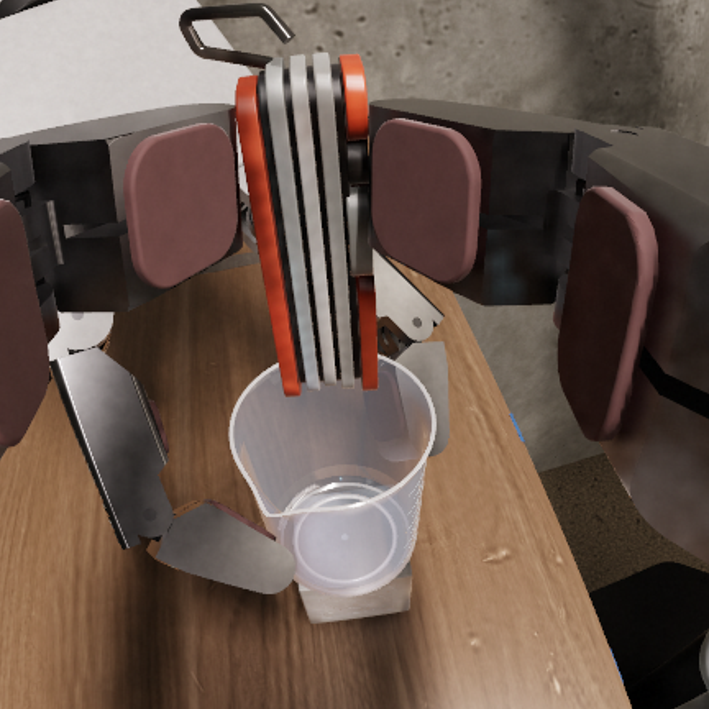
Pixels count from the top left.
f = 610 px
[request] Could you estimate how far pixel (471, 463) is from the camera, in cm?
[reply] 37.3 centimetres.
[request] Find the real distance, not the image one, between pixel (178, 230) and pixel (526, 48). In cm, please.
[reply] 70.4 centimetres.
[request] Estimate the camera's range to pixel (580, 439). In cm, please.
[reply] 134.0 centimetres.
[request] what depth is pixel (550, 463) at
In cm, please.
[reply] 138.6 centimetres.
